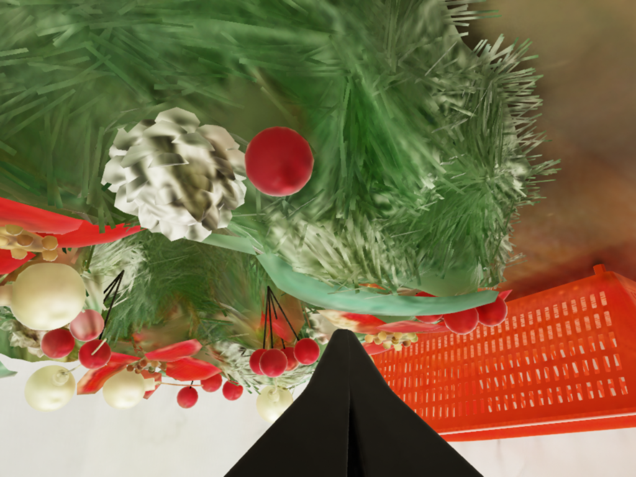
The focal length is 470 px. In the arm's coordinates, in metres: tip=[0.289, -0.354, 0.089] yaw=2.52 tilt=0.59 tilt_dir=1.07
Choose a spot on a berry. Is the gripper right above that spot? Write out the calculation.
Berry: at (288, 161)
Where the gripper would land: (331, 214)
Offset right in the image: about -0.010 m
Offset up in the image: about 0.028 m
Image right, in the arm's axes = (cos(yaw), sin(yaw)) = (cos(2.52), sin(2.52)) = (-0.813, 0.582)
Image up, in the arm's axes = (-sin(yaw), cos(yaw)) = (-0.582, -0.813)
Move = offset right * image right + offset up * image up = -0.010 * (-0.813, 0.582) + 0.028 * (-0.582, -0.813) = (-0.008, -0.029) m
Target = tip + move = (0.289, -0.354) + (-0.008, -0.029) = (0.281, -0.383) m
Distance to move = sqrt((-0.008)^2 + (-0.029)^2) = 0.030 m
Lined up (within 0.02 m)? 0.030 >= 0.02, so no
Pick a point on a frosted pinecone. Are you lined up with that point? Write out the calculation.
Frosted pinecone: at (153, 179)
Where the gripper would land: (331, 214)
Offset right in the image: about -0.046 m
Offset up in the image: about 0.019 m
Image right, in the arm's axes = (cos(yaw), sin(yaw)) = (cos(2.52), sin(2.52)) = (-0.813, 0.582)
Image up, in the arm's axes = (-sin(yaw), cos(yaw)) = (-0.582, -0.813)
Move = offset right * image right + offset up * image up = -0.046 * (-0.813, 0.582) + 0.019 * (-0.582, -0.813) = (0.026, -0.042) m
Target = tip + move = (0.289, -0.354) + (0.026, -0.042) = (0.315, -0.396) m
Distance to move = sqrt(0.026^2 + (-0.042)^2) = 0.049 m
Lined up (within 0.02 m)? 0.049 >= 0.02, so no
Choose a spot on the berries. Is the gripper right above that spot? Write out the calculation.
Berries: at (272, 358)
Where the gripper would land: (331, 214)
Offset right in the image: about -0.028 m
Offset up in the image: about -0.110 m
Image right, in the arm's axes = (cos(yaw), sin(yaw)) = (cos(2.52), sin(2.52)) = (-0.813, 0.582)
Image up, in the arm's axes = (-sin(yaw), cos(yaw)) = (-0.582, -0.813)
Move = offset right * image right + offset up * image up = -0.028 * (-0.813, 0.582) + (-0.110) * (-0.582, -0.813) = (0.087, 0.073) m
Target = tip + move = (0.289, -0.354) + (0.087, 0.073) = (0.376, -0.281) m
Distance to move = sqrt(0.087^2 + 0.073^2) = 0.114 m
Lined up (within 0.02 m)? 0.114 >= 0.02, so no
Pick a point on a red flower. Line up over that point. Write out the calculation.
Red flower: at (187, 364)
Where the gripper would land: (331, 214)
Offset right in the image: about -0.081 m
Offset up in the image: about -0.153 m
Image right, in the arm's axes = (cos(yaw), sin(yaw)) = (cos(2.52), sin(2.52)) = (-0.813, 0.582)
Image up, in the arm's axes = (-sin(yaw), cos(yaw)) = (-0.582, -0.813)
Move = offset right * image right + offset up * image up = -0.081 * (-0.813, 0.582) + (-0.153) * (-0.582, -0.813) = (0.155, 0.077) m
Target = tip + move = (0.289, -0.354) + (0.155, 0.077) = (0.444, -0.277) m
Distance to move = sqrt(0.155^2 + 0.077^2) = 0.173 m
Lined up already (within 0.02 m)? 0.173 >= 0.02, so no
